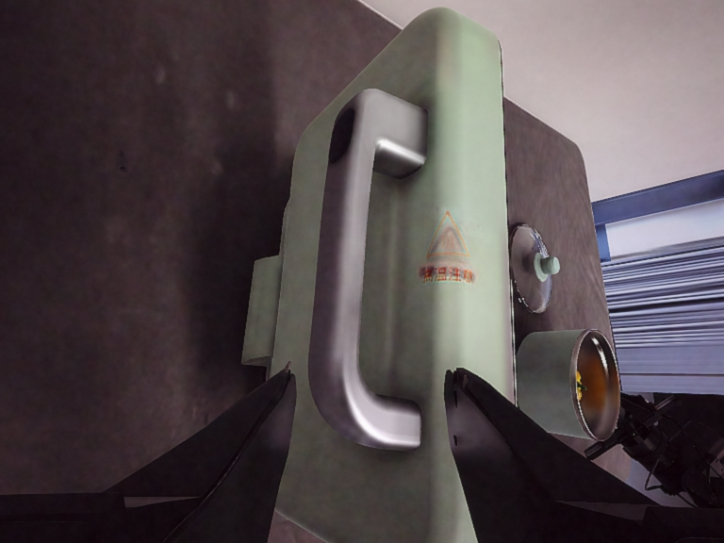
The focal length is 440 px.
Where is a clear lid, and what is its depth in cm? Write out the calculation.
Position in the image: (534, 257)
Endpoints: (533, 228), (536, 313)
Size in pixels = √((536 - 533)² + (313 - 228)²) = 85 px
True size ≈ 15.4 cm
Distance from the camera = focal length · true size / size in pixels = 440 · 15.4 / 85 = 79.7 cm
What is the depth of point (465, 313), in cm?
16.1
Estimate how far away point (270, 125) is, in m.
0.419
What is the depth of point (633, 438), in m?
0.703
